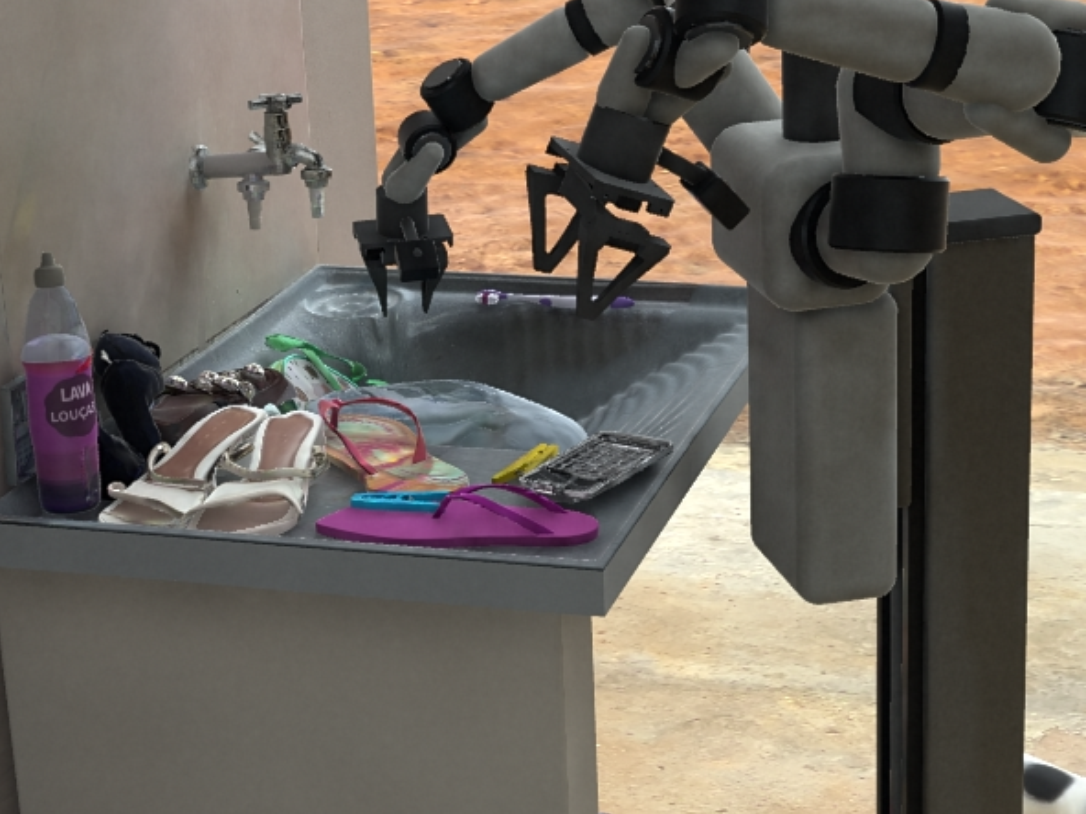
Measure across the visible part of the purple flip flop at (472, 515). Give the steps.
Actual size ≈ 22.9 cm
Edges: (323, 518), (584, 514)
Size in pixels = √((584 - 323)² + (518 - 514)²) = 261 px
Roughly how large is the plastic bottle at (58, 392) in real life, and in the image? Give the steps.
Actual size ≈ 20.4 cm
Edges: (52, 288), (66, 515)
Size in pixels = √((66 - 52)² + (515 - 288)²) = 227 px
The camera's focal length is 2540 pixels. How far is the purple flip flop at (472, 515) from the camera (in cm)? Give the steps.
Distance from the camera = focal length · actual size / size in pixels = 2540 · 22.9 / 261 = 222.9 cm
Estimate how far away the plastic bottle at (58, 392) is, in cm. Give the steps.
Distance from the camera = focal length · actual size / size in pixels = 2540 · 20.4 / 227 = 228.3 cm
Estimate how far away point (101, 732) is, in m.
2.30
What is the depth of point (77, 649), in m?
2.28
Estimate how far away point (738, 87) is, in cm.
230.8
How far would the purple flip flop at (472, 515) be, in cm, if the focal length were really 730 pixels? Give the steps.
Distance from the camera = focal length · actual size / size in pixels = 730 · 22.9 / 261 = 64.0 cm
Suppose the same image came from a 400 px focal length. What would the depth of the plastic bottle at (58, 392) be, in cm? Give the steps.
Distance from the camera = focal length · actual size / size in pixels = 400 · 20.4 / 227 = 35.9 cm
